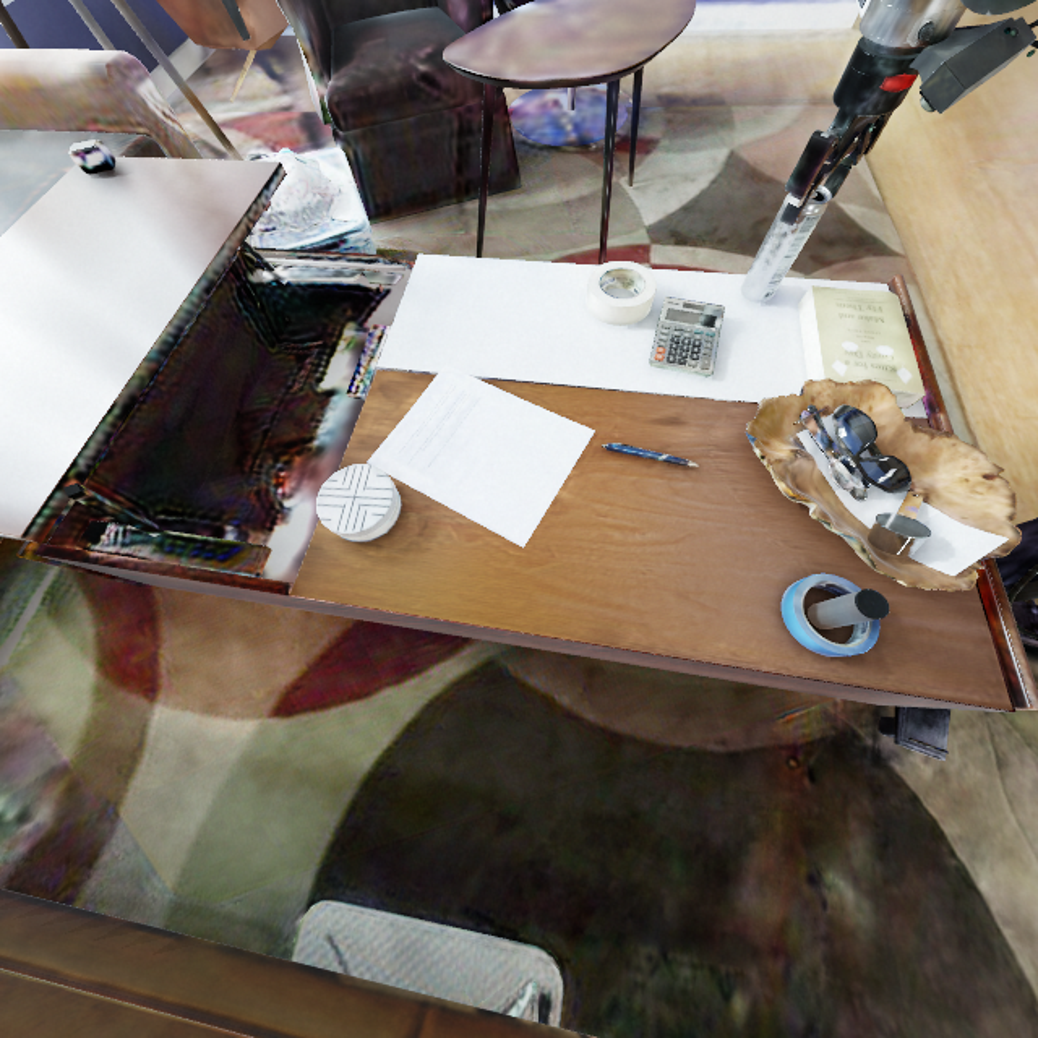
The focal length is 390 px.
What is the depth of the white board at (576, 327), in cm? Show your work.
Actual span ≈ 70.3 cm
Opposite edges: (396, 316), (802, 342)
Span in pixels = √((802 − 396)² + (342 − 316)²) = 407 px
Depth = focal length × actual span ÷ span in pixels = 390 × 70.3 ÷ 407 = 67.4 cm
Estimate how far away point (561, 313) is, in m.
0.697
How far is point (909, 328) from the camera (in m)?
0.638
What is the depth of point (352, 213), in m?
1.124
